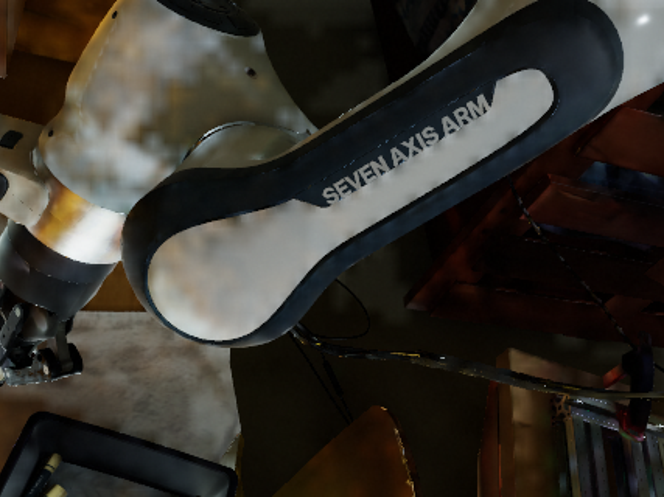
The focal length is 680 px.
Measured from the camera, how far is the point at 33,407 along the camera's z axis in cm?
58.1

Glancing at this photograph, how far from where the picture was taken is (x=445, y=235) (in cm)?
188.2

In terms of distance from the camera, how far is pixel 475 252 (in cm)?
165.9

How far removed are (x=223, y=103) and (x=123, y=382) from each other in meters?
0.33

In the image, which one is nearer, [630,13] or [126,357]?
[630,13]

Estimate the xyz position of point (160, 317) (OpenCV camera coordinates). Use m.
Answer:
(-0.084, 0.034, 0.336)

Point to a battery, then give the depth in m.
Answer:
[44, 471], 0.541 m

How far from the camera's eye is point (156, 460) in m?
0.55

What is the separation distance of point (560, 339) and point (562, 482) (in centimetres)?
132.8

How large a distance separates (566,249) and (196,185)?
4.837 ft

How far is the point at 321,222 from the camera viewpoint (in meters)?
0.32

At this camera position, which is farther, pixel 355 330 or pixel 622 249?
pixel 622 249

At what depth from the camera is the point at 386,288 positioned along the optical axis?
1.86 metres

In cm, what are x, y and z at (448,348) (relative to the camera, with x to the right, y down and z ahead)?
(30.9, 26.5, 181.6)

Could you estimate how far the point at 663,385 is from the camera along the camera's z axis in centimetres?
203.7

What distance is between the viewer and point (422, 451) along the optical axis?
1.60 m

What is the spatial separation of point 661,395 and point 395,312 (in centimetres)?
144.5

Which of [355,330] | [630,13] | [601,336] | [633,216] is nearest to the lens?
[630,13]
